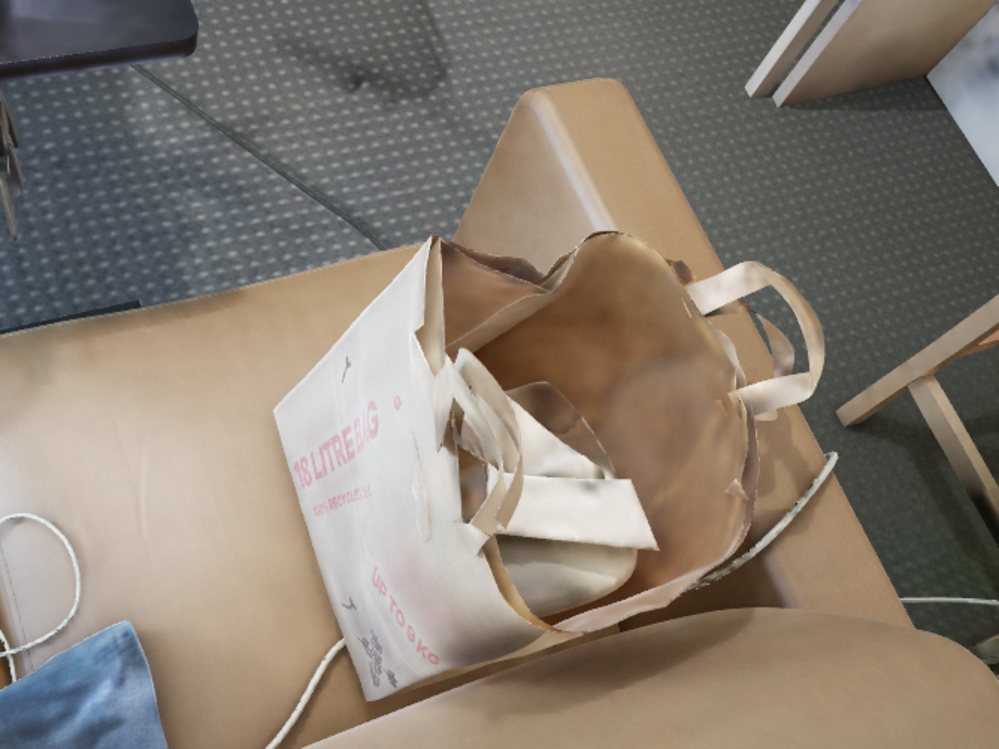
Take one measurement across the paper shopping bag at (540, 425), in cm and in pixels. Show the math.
Actual size ≈ 46.4 cm
Edge pixels: (298, 500), (824, 339)
Size in pixels = √((824 - 298)² + (500 - 339)²) = 550 px
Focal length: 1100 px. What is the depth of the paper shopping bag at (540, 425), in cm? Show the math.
Depth = focal length · actual size / size in pixels = 1100 · 46.4 / 550 = 92.8 cm
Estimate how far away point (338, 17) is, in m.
1.965
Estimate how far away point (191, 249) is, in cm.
169.7
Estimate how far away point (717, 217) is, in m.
1.989
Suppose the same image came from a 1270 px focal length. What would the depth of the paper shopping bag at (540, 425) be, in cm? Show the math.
Depth = focal length · actual size / size in pixels = 1270 · 46.4 / 550 = 107.1 cm
